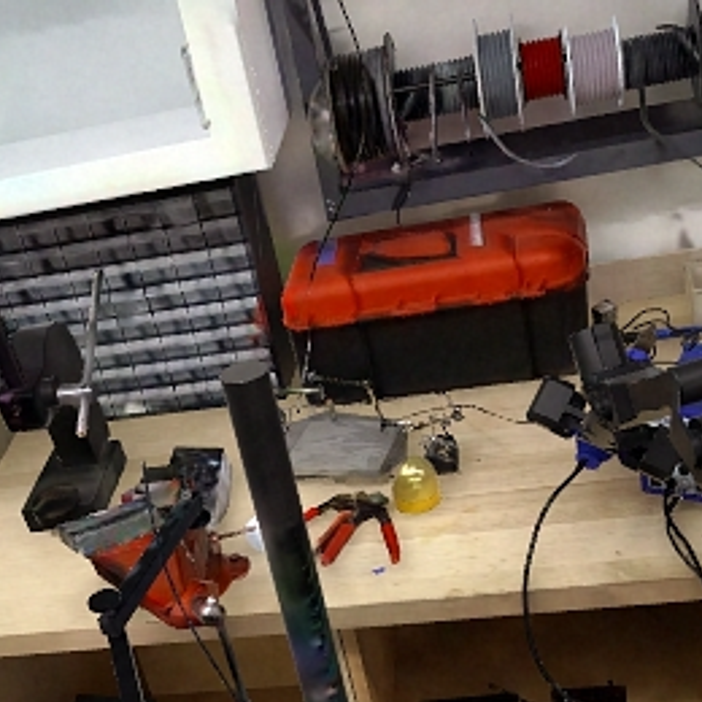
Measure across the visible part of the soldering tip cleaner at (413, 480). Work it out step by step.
Physical size ≈ 8.0 cm
Edge pixels: (409, 456), (420, 512)
Size in the image = sqrt((420 - 409)^2 + (512 - 456)^2) = 57 px
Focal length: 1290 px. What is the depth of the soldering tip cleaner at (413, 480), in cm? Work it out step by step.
Depth = focal length * physical size / size in the image = 1290 * 8.0 / 57 = 181.1 cm
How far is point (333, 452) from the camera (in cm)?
193.2
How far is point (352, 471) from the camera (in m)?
1.879
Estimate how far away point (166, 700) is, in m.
2.863
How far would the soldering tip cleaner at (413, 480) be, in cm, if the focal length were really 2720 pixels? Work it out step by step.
Depth = focal length * physical size / size in the image = 2720 * 8.0 / 57 = 381.8 cm
